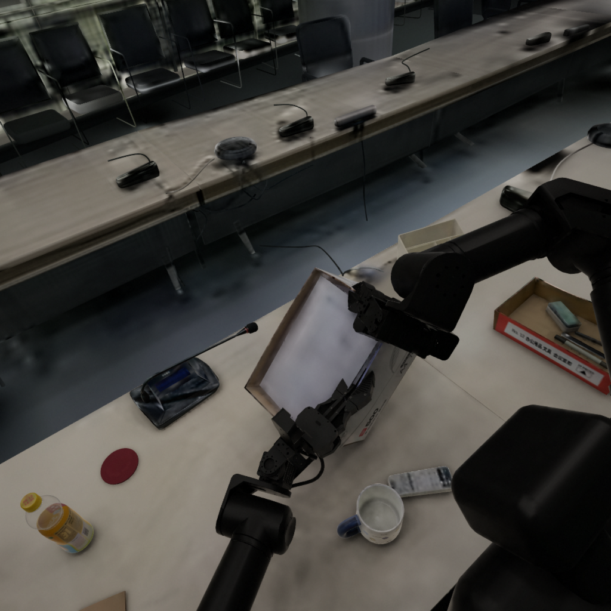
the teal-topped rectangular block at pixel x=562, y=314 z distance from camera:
121.8 centimetres
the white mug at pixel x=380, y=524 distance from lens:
88.8 centimetres
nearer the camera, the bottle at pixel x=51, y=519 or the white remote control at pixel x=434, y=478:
the bottle
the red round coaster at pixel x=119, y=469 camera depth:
101.9 centimetres
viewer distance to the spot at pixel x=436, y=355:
70.0 centimetres
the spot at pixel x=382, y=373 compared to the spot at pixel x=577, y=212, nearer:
the spot at pixel x=577, y=212
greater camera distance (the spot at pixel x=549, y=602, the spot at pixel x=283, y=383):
the spot at pixel x=283, y=383
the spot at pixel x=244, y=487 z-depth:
79.6 centimetres
